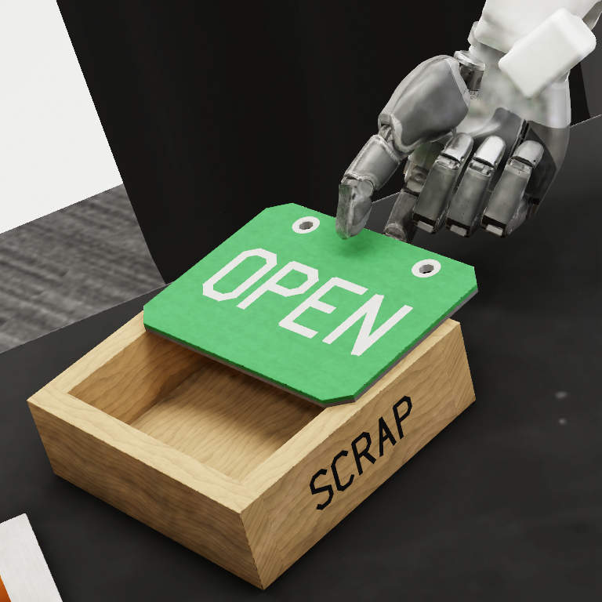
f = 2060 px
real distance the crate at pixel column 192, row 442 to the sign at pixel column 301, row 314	99 millimeters
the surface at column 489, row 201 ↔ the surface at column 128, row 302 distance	262 millimeters
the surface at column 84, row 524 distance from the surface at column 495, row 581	248 millimeters
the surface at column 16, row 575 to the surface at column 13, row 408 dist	167 millimeters
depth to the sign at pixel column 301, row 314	1178 millimeters
